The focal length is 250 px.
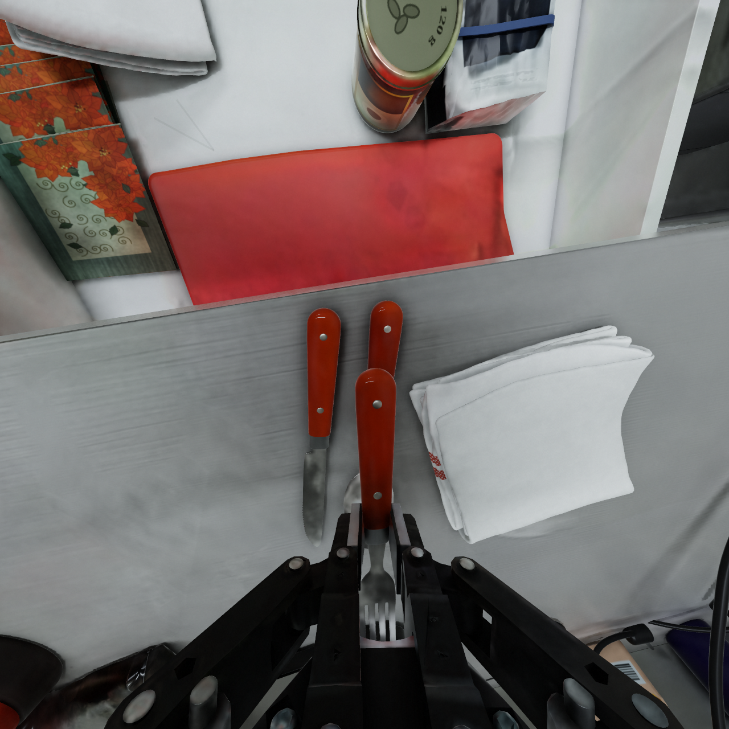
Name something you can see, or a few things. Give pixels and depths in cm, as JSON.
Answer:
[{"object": "red handled fork", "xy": [380, 389], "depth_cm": 11.8}, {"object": "white folded towel", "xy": [502, 476], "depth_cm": 18.6}]

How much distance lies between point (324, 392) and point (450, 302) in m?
0.099

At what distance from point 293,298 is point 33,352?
0.149 m

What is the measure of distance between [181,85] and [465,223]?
31.4cm

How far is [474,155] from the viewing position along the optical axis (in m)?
0.279

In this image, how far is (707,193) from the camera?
22.40 inches

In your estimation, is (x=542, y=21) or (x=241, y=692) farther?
(x=542, y=21)

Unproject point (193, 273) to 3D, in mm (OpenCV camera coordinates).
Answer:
(-194, -104, 289)

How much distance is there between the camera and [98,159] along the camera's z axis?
0.239 meters

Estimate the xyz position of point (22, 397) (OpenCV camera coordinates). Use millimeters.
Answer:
(-205, 20, 152)

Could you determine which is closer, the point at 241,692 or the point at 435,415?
the point at 241,692

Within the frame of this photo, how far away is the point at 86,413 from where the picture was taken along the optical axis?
161 millimetres

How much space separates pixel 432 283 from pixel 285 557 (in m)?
0.267

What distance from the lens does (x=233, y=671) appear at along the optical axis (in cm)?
7.2

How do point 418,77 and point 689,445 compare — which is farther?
point 689,445

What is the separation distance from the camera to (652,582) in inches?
13.43

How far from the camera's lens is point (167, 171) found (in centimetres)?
25.3

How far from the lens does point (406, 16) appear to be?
0.176 metres
